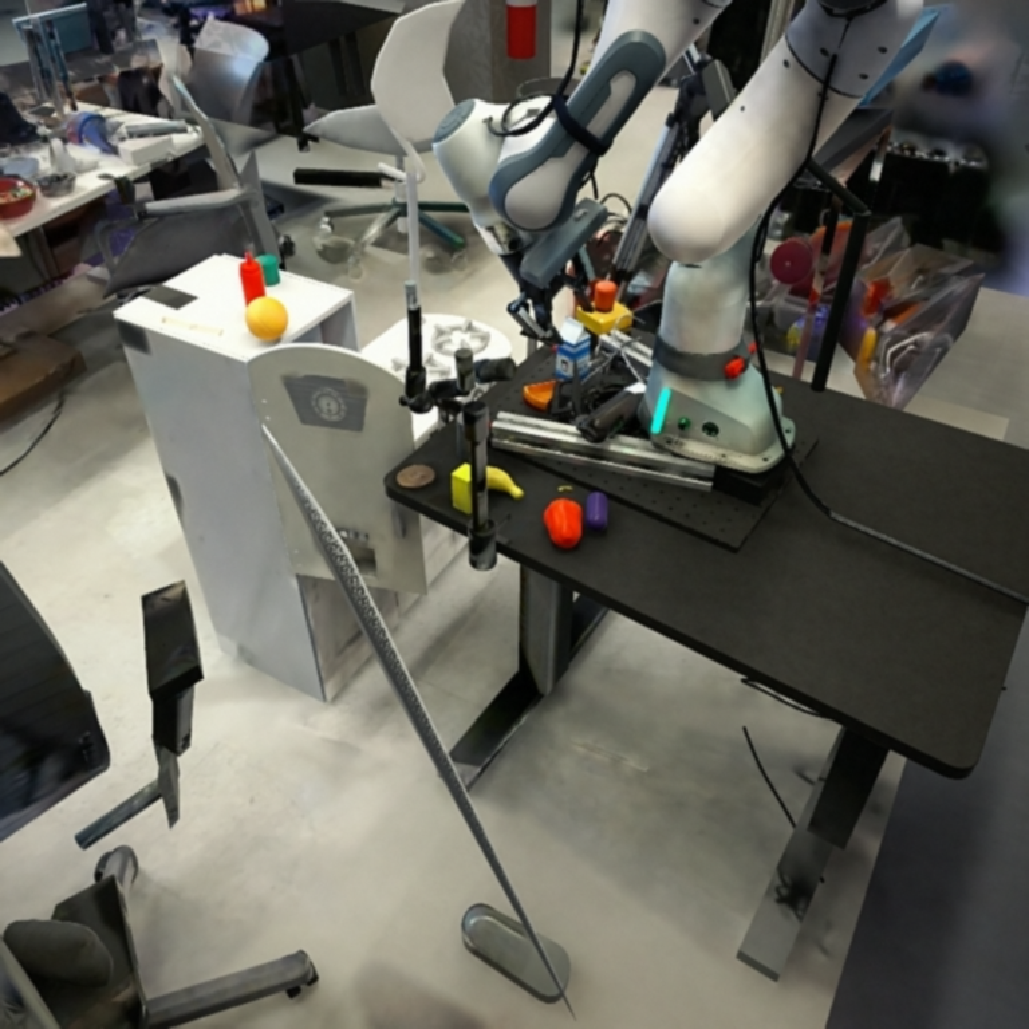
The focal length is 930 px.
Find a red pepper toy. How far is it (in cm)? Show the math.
Pixel: (570, 533)
Opposite edges: (562, 500), (562, 546)
Size in the image = 546 - 500 = 46 px
Actual size: about 6.3 cm
Distance = focal length * actual size / size in the image = 930 * 6.3 / 46 = 127.4 cm
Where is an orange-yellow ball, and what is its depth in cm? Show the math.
Pixel: (269, 314)
Opposite edges: (245, 318), (288, 318)
Size in the image = 288 - 245 = 43 px
Actual size: about 6.2 cm
Distance = focal length * actual size / size in the image = 930 * 6.2 / 43 = 134.1 cm
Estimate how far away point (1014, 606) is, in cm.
117.6
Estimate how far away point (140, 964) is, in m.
1.537
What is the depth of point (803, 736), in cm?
187.1
